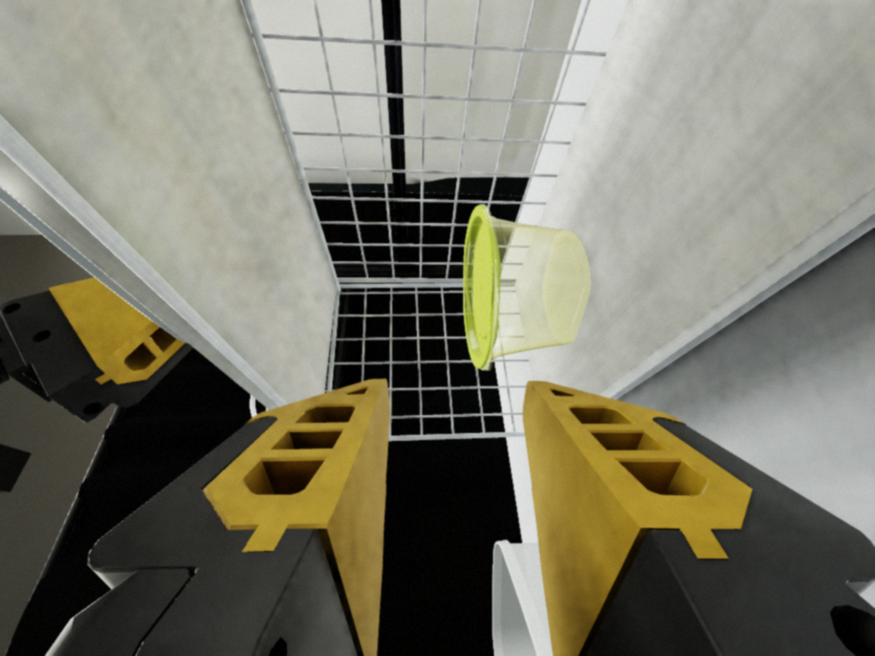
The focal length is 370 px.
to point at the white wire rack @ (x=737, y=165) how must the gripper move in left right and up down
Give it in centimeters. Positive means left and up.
(-8.9, +6.0)
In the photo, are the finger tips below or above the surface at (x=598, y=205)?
below
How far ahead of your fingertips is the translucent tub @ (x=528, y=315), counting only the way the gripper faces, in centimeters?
9.9
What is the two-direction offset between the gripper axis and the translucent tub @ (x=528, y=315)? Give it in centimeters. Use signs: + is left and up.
(-4.6, -2.5)
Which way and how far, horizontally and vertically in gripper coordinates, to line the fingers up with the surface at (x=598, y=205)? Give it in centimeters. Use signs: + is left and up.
(-8.2, +3.1)
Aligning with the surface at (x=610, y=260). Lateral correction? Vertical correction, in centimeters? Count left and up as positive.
(-8.4, +0.9)
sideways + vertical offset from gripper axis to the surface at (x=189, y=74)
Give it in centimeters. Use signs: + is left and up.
(+8.8, +8.5)
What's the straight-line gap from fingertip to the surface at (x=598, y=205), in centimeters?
15.1
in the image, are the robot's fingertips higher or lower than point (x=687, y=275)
lower
